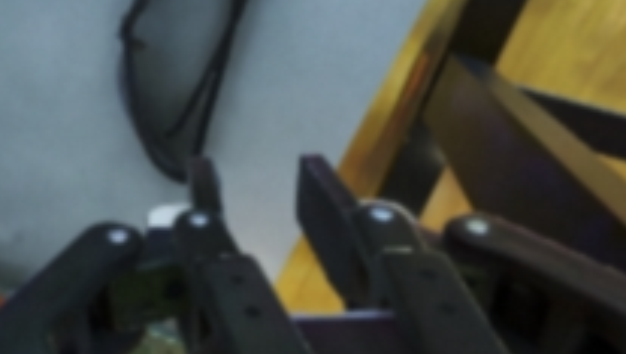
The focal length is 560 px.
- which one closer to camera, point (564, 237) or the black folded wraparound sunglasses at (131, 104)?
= black folded wraparound sunglasses at (131, 104)
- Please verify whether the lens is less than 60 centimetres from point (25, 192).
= Yes
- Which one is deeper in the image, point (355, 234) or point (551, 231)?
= point (551, 231)
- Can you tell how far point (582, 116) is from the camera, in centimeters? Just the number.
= 92.4
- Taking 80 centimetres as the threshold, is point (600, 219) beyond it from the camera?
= No
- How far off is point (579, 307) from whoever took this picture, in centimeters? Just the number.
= 11.9
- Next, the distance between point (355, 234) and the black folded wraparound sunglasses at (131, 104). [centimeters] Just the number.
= 12.0
